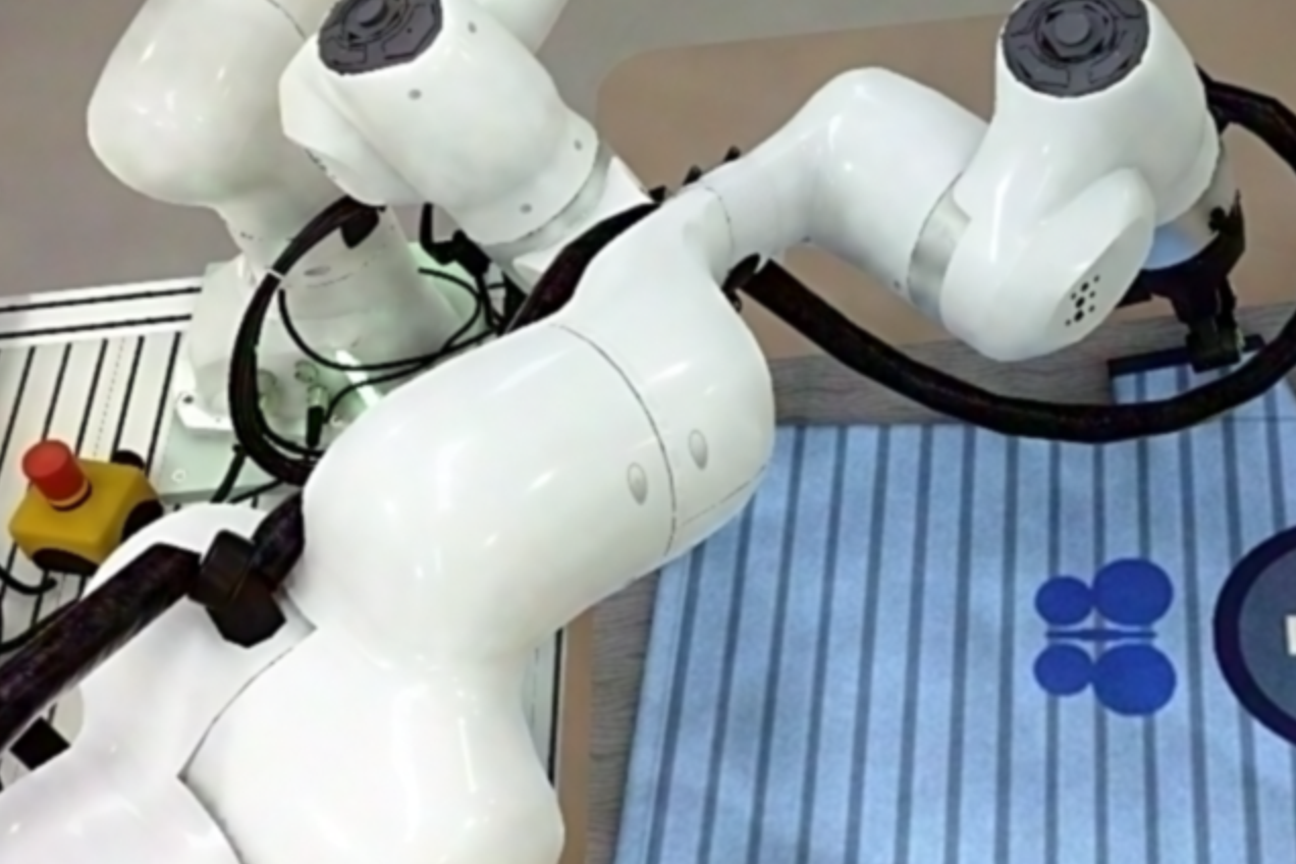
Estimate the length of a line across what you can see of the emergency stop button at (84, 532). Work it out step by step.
True span ≈ 8.7 cm
Endpoints: (78, 576), (94, 460)
Span in pixels = sqrt((94 - 78)^2 + (576 - 460)^2) = 117 px
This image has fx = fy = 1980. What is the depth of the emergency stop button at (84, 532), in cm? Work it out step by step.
Distance = focal length * true span / span in pixels = 1980 * 8.7 / 117 = 147.2 cm
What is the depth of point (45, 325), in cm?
164.5
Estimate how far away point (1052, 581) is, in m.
1.134
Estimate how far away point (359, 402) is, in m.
1.511
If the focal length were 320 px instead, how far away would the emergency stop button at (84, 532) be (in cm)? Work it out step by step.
Distance = focal length * true span / span in pixels = 320 * 8.7 / 117 = 23.8 cm
